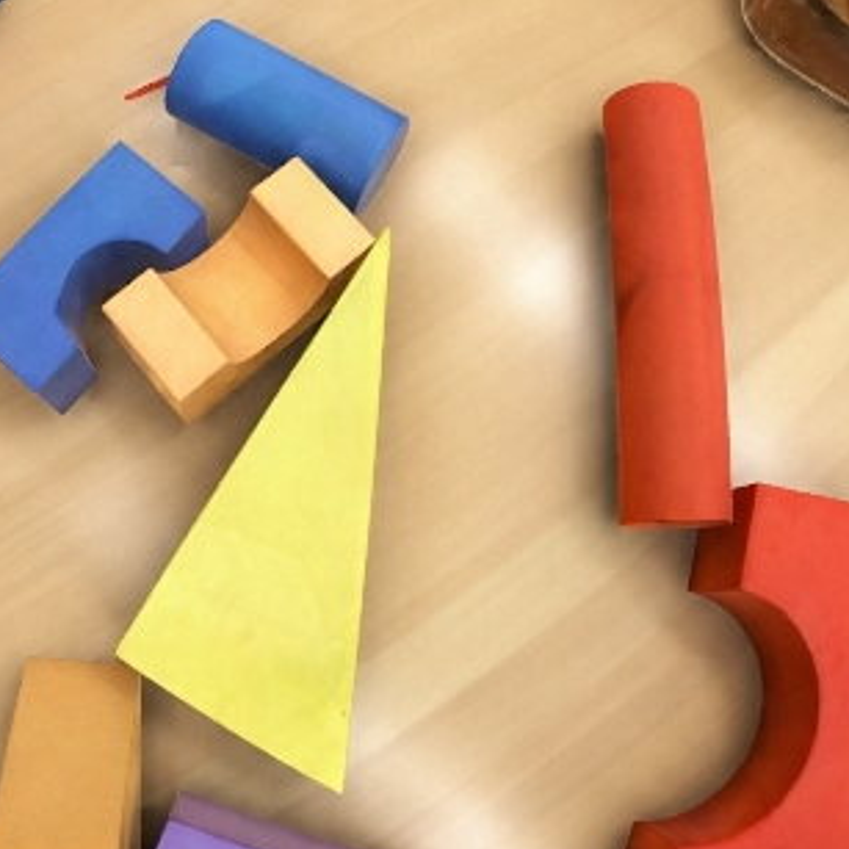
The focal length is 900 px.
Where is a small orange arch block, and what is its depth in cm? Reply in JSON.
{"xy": [286, 253], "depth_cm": 27.2}
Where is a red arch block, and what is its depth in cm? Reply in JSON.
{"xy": [814, 833], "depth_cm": 21.7}
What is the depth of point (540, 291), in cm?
30.5
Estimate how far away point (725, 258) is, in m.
0.314
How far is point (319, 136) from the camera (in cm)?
27.8
